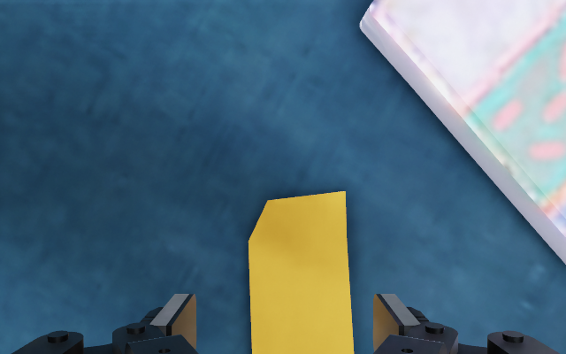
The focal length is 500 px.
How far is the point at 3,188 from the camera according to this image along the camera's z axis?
0.246 metres

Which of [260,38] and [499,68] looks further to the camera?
[260,38]

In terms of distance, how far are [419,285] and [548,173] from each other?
0.080m

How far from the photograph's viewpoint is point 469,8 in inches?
8.32

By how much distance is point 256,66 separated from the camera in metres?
0.245

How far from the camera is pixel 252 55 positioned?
0.245 m

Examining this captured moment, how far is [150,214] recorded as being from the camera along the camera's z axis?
247mm

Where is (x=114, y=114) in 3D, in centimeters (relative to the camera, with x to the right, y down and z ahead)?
(-8.3, -3.1, 24.5)

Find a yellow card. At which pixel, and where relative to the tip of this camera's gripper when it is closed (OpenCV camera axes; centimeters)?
(299, 268), offset (0.7, -0.7, 6.8)

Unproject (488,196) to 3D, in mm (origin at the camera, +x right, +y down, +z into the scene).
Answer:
(102, 10, 248)

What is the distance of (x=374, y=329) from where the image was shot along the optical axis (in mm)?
176

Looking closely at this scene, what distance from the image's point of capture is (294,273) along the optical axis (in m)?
0.245

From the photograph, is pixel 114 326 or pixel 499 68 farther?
pixel 114 326

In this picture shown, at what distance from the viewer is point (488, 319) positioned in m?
0.249

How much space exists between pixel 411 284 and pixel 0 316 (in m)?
0.205

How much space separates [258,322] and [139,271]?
64 mm

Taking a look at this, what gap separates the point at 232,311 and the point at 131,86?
0.399 ft

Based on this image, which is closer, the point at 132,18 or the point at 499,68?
the point at 499,68
